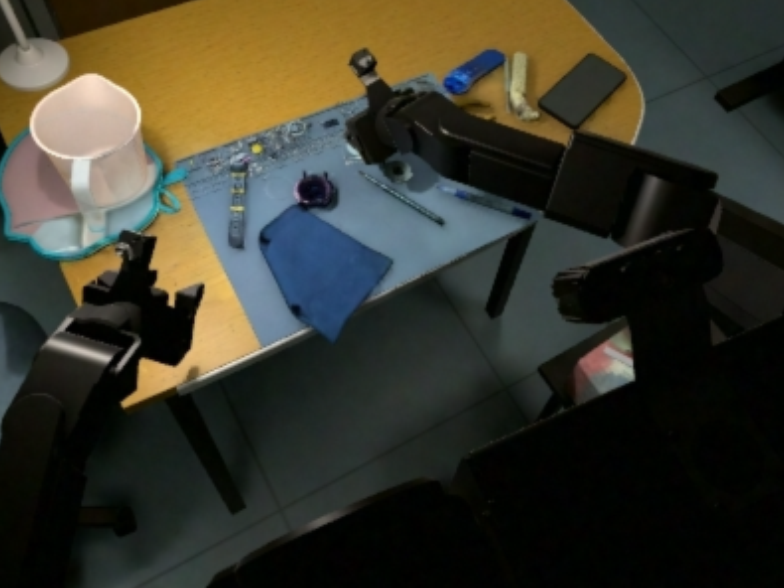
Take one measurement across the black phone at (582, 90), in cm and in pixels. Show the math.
Actual span ≈ 8.2 cm
Endpoints: (565, 73), (599, 107)
Span in pixels = √((599 - 565)² + (107 - 73)²) = 48 px
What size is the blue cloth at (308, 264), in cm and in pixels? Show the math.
Actual span ≈ 17.1 cm
Endpoints: (260, 231), (363, 301)
Span in pixels = √((363 - 260)² + (301 - 231)²) = 125 px
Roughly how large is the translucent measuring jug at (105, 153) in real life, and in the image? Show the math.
Actual span ≈ 16.0 cm
Endpoints: (64, 85), (132, 197)
Span in pixels = √((132 - 64)² + (197 - 85)²) = 131 px
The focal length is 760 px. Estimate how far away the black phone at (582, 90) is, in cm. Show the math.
Depth = focal length · actual span / span in pixels = 760 · 8.2 / 48 = 129.8 cm
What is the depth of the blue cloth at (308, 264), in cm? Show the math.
Depth = focal length · actual span / span in pixels = 760 · 17.1 / 125 = 104.0 cm
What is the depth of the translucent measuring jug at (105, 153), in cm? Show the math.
Depth = focal length · actual span / span in pixels = 760 · 16.0 / 131 = 92.8 cm
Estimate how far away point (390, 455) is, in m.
1.759
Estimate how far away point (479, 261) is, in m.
2.057
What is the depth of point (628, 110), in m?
1.218
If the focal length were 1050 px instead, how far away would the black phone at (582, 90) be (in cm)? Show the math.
Depth = focal length · actual span / span in pixels = 1050 · 8.2 / 48 = 179.4 cm
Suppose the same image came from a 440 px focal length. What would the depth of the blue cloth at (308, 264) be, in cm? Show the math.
Depth = focal length · actual span / span in pixels = 440 · 17.1 / 125 = 60.2 cm
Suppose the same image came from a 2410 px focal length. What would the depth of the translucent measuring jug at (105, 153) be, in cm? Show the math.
Depth = focal length · actual span / span in pixels = 2410 · 16.0 / 131 = 294.4 cm
